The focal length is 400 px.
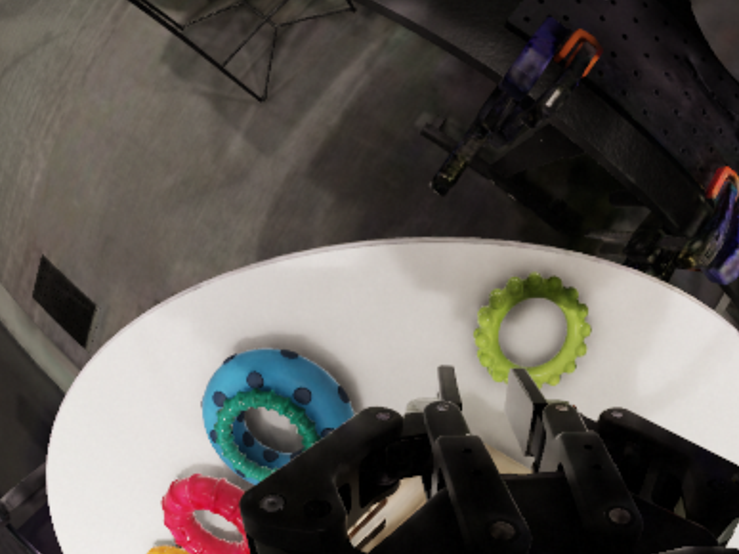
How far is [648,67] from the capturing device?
0.258 meters

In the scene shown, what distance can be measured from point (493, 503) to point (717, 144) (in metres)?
0.388

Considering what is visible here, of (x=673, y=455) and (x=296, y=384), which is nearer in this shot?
(x=673, y=455)

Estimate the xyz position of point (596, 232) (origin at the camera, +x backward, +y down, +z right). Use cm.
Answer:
(-46.7, -6.3, 29.5)

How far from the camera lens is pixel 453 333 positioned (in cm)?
22.0

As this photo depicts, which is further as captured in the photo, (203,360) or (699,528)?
(203,360)

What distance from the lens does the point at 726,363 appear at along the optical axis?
8.00 inches

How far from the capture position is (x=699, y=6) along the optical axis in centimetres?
19.3

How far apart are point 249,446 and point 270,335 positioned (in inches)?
2.77

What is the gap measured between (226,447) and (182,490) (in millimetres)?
75

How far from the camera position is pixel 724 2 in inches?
6.62

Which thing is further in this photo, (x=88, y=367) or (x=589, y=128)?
(x=589, y=128)

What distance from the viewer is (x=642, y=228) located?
35.1cm

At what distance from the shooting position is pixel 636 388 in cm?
21.4

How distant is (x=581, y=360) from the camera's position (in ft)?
0.704

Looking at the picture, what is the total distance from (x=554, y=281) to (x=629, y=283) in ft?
0.186

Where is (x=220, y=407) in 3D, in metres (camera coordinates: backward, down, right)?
(-0.212, 0.073, -0.087)
